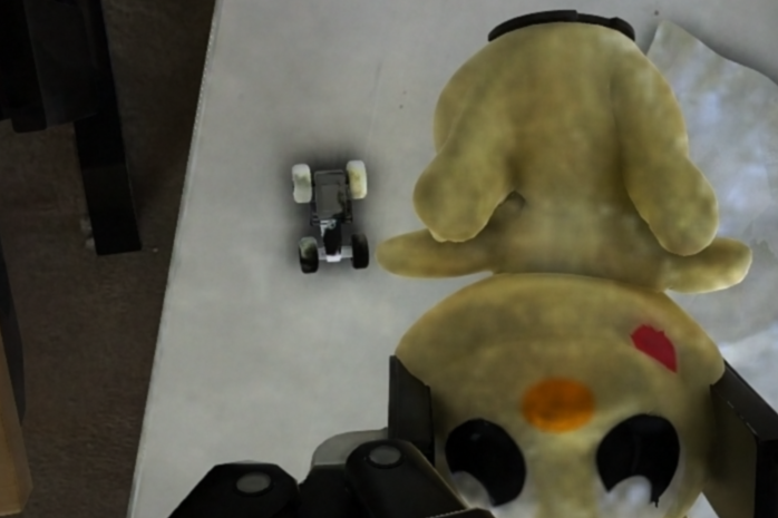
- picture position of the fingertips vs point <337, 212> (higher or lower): lower
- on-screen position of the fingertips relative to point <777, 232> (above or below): below
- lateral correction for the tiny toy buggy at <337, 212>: left
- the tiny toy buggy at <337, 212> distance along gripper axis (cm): 12
